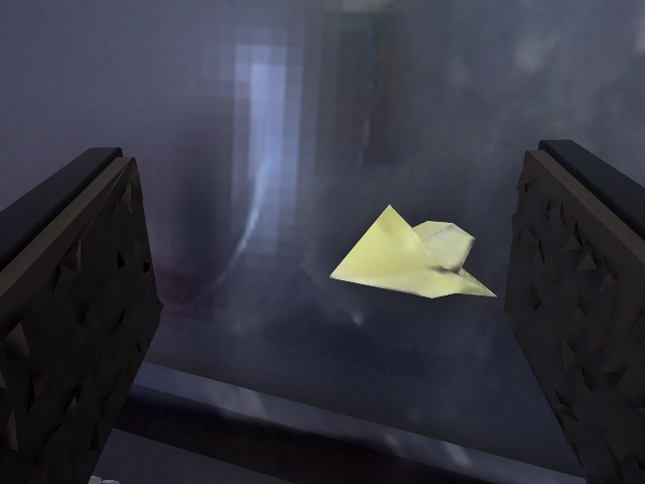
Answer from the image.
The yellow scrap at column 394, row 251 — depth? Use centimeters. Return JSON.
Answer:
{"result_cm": 10.5}
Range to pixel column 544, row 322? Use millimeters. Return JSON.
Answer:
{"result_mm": 68}
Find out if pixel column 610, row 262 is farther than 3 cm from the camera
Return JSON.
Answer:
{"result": true}
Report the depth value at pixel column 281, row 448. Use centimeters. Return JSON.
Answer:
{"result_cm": 11.5}
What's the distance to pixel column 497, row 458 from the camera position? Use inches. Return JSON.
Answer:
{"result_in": 4.5}
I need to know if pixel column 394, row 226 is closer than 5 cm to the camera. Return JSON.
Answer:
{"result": false}
